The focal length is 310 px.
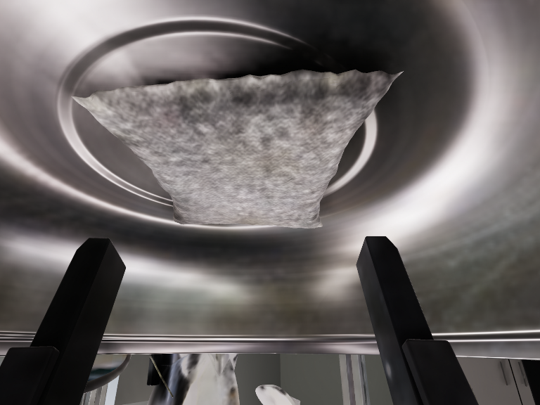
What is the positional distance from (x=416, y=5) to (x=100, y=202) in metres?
0.175

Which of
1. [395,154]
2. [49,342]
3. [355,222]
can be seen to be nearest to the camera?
[49,342]

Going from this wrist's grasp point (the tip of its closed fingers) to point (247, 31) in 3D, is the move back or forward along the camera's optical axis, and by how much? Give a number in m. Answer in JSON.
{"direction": "back", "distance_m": 0.024}

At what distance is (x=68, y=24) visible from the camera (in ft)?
0.260

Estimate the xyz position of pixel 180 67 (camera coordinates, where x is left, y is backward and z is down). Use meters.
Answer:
(0.028, -0.094, -0.042)

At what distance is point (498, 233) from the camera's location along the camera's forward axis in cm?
13.9

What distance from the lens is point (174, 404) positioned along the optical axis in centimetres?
59.6

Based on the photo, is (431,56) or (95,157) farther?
(95,157)

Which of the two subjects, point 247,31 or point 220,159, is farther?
point 220,159

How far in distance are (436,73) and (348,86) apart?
31mm

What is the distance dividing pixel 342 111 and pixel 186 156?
0.053 m

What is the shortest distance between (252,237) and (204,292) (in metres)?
0.056

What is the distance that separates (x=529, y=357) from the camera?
0.137 m

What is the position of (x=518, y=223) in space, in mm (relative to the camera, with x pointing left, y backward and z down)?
(-101, -129, 8)

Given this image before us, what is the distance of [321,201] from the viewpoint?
0.179 m

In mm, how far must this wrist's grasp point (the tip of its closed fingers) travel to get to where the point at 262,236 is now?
116

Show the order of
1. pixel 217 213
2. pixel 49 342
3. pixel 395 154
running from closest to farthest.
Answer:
pixel 49 342, pixel 395 154, pixel 217 213

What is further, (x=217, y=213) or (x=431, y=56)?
(x=217, y=213)

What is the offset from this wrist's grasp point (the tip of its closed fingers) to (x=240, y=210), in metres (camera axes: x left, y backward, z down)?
(0.004, -0.046, -0.013)

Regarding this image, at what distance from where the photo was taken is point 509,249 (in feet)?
0.446

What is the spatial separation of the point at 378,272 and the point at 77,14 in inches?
4.24

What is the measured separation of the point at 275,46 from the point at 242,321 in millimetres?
194

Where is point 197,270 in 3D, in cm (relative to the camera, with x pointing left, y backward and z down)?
(5.5, -22.9, 5.1)

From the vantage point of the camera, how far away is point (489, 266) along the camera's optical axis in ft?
0.480

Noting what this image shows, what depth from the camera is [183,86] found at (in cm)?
8.4

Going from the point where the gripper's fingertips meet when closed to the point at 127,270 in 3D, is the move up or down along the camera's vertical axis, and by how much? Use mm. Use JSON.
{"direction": "down", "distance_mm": 30}

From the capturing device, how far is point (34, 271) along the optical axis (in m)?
0.168
